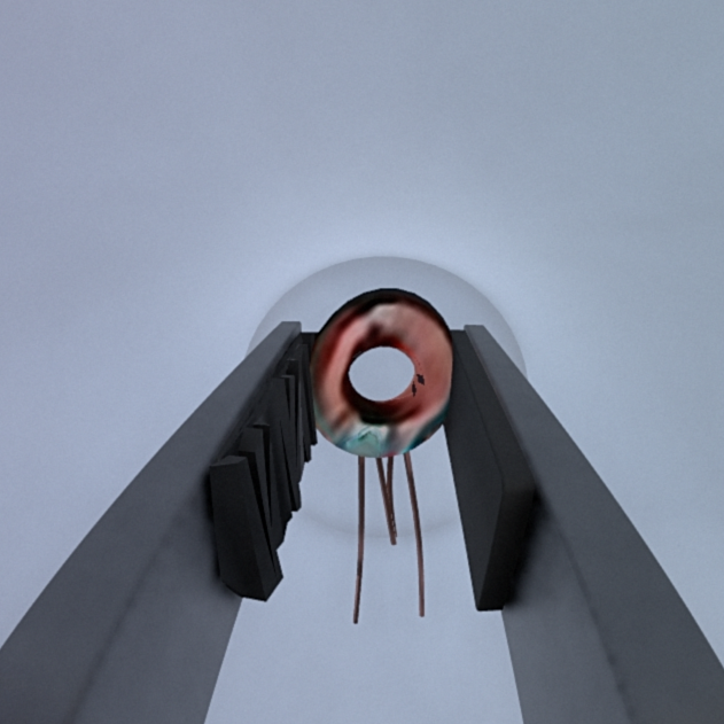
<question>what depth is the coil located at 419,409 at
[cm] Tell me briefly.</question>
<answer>8cm from the camera.</answer>
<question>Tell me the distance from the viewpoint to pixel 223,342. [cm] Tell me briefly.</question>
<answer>That's 12cm.</answer>
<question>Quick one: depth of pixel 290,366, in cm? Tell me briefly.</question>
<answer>Maybe 6cm.</answer>
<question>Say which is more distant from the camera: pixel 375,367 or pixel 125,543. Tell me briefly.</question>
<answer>Pixel 375,367 is deeper.</answer>
